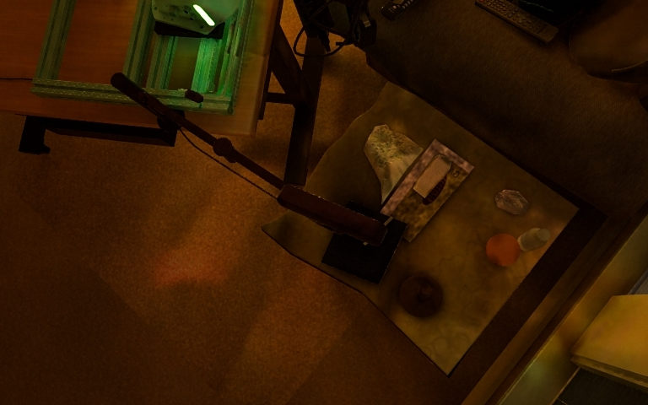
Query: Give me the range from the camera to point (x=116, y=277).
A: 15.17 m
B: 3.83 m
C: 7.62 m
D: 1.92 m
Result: D
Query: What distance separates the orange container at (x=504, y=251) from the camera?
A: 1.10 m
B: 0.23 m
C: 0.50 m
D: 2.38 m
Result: A
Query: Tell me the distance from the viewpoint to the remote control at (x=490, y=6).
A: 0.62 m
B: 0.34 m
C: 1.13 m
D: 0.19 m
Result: C
